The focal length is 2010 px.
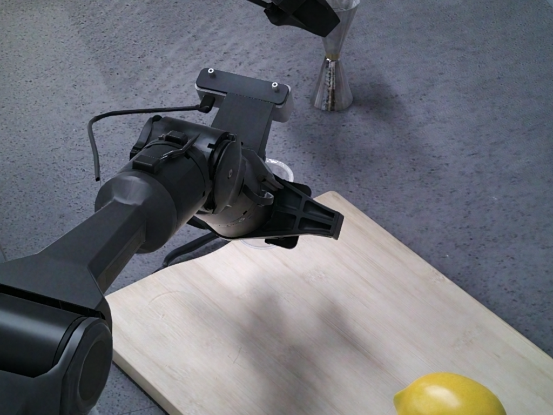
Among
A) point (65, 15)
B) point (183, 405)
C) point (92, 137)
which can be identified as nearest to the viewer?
point (92, 137)

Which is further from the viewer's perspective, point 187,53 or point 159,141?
point 187,53

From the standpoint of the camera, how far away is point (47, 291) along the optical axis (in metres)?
1.209

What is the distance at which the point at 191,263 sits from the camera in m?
1.694

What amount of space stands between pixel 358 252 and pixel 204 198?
357mm

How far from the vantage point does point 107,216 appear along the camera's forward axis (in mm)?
1295

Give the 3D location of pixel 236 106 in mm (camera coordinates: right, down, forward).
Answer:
(-30, -76, 1515)

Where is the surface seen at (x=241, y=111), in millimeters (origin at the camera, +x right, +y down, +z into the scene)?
(-27, -72, 1512)

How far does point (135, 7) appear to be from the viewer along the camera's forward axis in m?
2.044

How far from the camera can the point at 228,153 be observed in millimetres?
1390

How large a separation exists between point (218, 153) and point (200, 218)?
102 mm

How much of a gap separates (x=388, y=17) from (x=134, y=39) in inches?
10.16

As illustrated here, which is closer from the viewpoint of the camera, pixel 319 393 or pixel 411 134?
pixel 319 393

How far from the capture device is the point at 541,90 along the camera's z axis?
193.9 centimetres

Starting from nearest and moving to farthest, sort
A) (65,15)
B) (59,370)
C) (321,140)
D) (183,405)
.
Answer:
(59,370) < (183,405) < (321,140) < (65,15)

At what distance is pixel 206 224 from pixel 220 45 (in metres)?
0.475

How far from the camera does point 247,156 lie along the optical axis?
1497 mm

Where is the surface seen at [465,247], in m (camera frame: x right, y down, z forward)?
(0.165, 0.035, 1.748)

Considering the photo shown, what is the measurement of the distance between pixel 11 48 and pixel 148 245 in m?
0.700

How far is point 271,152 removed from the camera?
1.853 metres

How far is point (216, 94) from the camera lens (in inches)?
60.29

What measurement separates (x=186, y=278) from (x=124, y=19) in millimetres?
434
